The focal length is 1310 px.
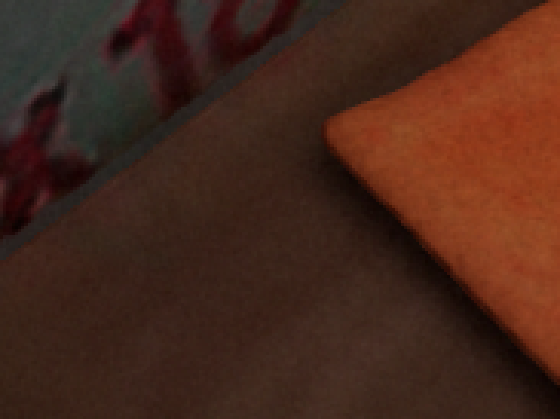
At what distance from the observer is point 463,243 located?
0.186 m

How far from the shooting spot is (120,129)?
20.7 cm

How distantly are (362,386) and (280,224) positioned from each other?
1.20 inches

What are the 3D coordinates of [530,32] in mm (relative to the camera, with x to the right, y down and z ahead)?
(41, -29, 210)

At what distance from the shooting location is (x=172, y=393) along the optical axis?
185 millimetres

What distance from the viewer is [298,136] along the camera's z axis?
8.27 inches

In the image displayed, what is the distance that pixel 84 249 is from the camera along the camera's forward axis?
200 mm

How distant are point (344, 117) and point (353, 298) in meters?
0.029

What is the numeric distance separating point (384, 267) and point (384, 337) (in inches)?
0.47

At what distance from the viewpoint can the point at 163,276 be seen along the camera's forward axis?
19.6 centimetres

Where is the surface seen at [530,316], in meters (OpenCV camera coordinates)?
(0.035, 0.015, 0.179)

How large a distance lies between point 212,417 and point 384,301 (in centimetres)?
3.0

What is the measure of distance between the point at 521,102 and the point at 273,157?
0.040 metres

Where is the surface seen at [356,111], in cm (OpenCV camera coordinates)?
(1.2, -1.5, 20.3)

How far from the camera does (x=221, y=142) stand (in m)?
0.210

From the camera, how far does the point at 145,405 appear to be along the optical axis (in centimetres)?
18.4

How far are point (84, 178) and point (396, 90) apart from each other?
2.00 inches

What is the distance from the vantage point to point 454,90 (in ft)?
0.667
